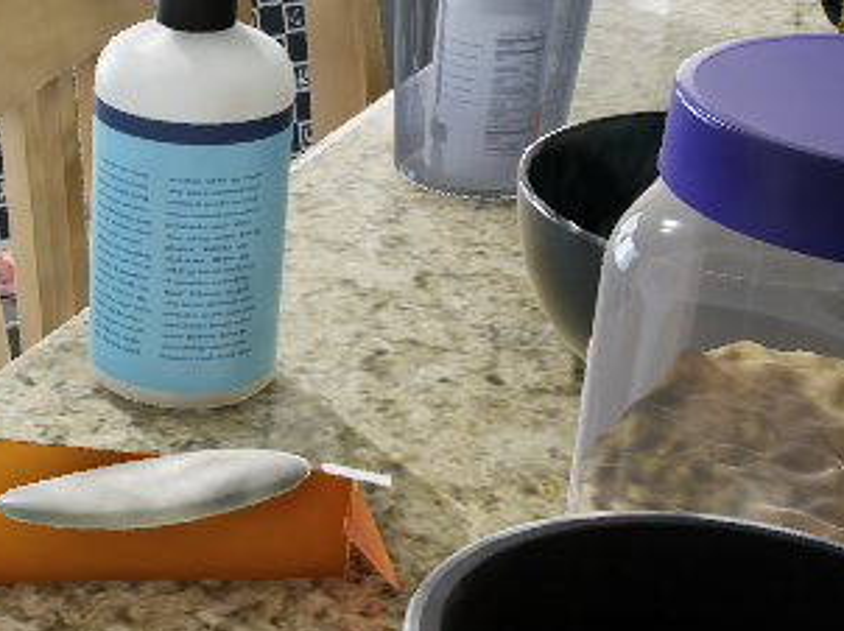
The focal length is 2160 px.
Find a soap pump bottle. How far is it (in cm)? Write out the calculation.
Pixel: (191, 210)
Edges: (184, 407), (196, 33)
Size in the image = sqrt((196 - 184)**2 + (407 - 33)**2) = 374 px
Real size ~ 12.7 cm
Depth = focal length * real size / size in the image = 2160 * 12.7 / 374 = 73.3 cm
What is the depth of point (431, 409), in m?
0.760
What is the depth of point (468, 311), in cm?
83.7
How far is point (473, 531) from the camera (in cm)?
68.4
